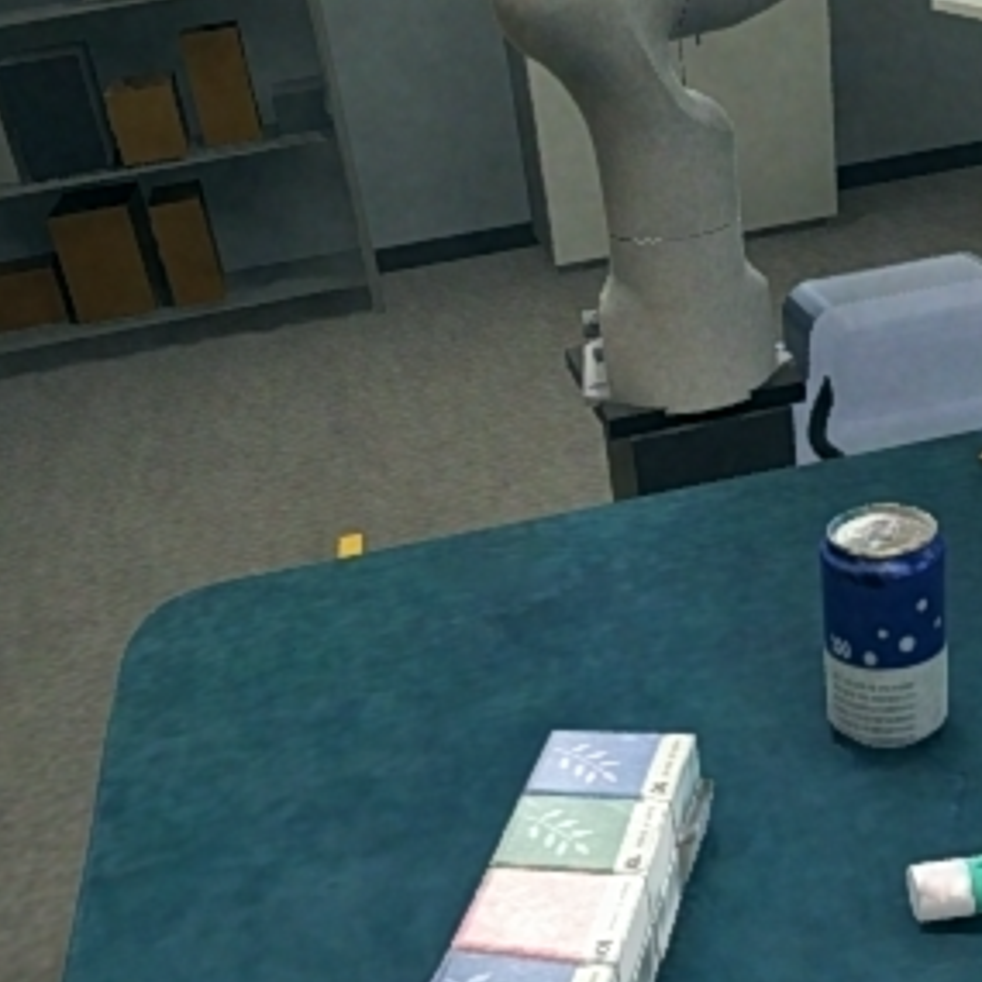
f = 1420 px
Q: Give your best guess for how wide the blue white drink can at (904, 663) is. In centimeters, please. Return JSON.
A: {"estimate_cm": 6.2}
Q: I'd like the real length of the blue white drink can at (904, 663), please. In centimeters, please. Return JSON.
A: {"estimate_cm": 12.7}
Q: Depth of the blue white drink can at (904, 663) from the viewer, in centimeters? Return JSON.
A: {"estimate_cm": 71.8}
